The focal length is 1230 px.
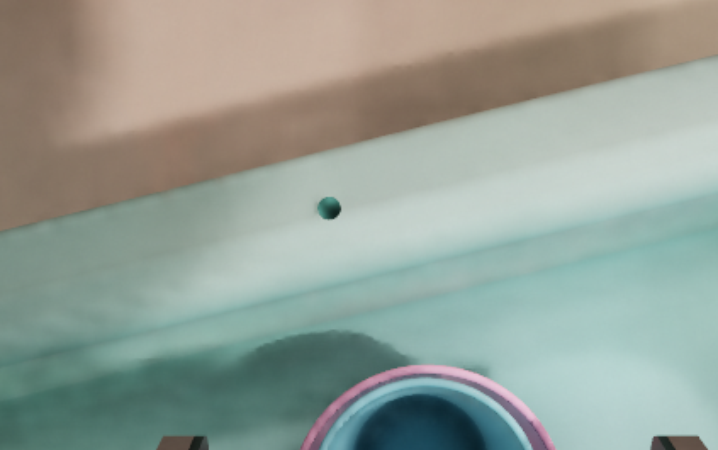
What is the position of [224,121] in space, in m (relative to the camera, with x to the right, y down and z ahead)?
(-0.034, -0.026, 0.314)

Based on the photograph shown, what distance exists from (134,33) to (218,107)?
29 mm

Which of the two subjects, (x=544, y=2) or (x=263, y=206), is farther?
(x=544, y=2)

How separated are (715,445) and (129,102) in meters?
0.17

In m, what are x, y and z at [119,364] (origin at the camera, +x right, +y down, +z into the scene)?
(-0.046, 0.027, 0.237)

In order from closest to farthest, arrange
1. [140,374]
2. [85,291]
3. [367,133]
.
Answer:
[85,291]
[140,374]
[367,133]

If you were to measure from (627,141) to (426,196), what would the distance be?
34 mm

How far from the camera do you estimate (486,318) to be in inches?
10.14

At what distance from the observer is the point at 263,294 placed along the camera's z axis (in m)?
0.20

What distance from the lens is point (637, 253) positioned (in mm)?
253

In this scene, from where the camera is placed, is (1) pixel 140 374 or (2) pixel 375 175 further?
(1) pixel 140 374

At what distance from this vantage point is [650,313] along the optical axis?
0.26 metres

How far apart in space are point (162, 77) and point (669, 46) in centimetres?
13.0

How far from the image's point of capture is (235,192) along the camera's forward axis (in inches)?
8.10

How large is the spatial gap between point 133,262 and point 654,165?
0.283ft

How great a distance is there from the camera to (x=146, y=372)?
0.25m

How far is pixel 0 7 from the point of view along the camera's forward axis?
32.0cm

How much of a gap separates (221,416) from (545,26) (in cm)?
13.2

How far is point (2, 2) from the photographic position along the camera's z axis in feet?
1.05

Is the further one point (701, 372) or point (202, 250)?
point (701, 372)

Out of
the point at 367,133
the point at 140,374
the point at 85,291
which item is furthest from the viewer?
the point at 367,133

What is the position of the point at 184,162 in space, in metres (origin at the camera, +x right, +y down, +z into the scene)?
(-0.044, -0.016, 0.313)

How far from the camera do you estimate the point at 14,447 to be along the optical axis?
0.26 metres
